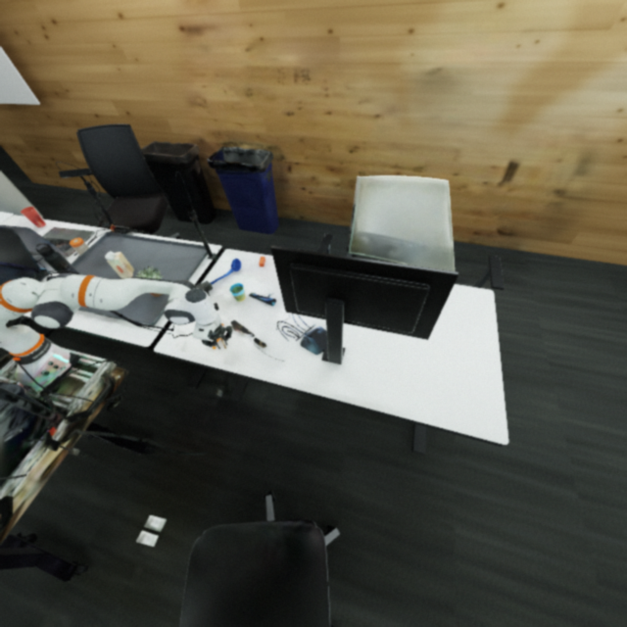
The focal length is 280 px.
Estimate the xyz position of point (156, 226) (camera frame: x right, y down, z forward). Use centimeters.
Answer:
(-134.6, -74.2, 243.1)

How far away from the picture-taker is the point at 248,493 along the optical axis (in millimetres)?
1610

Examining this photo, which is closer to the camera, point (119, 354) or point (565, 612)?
point (565, 612)

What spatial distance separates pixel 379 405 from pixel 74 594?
1784 millimetres

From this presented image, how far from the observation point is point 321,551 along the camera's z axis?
39.95 inches

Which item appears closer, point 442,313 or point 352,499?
point 442,313

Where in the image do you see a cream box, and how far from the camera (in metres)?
[120, 258], 1.570 metres

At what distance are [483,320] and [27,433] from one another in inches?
77.27

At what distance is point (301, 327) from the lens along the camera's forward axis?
4.445ft

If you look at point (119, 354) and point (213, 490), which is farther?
point (119, 354)

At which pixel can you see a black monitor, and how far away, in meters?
(320,280), 0.885 meters

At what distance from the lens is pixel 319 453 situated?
67.42 inches

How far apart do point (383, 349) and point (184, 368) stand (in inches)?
61.50

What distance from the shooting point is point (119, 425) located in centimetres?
189.7

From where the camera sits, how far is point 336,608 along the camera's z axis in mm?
1307

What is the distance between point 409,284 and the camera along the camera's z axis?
31.52 inches

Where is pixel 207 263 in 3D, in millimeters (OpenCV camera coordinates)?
(-634, -301, 1694)

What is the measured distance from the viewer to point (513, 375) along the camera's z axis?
6.318 ft

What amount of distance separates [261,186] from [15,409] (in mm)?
2283
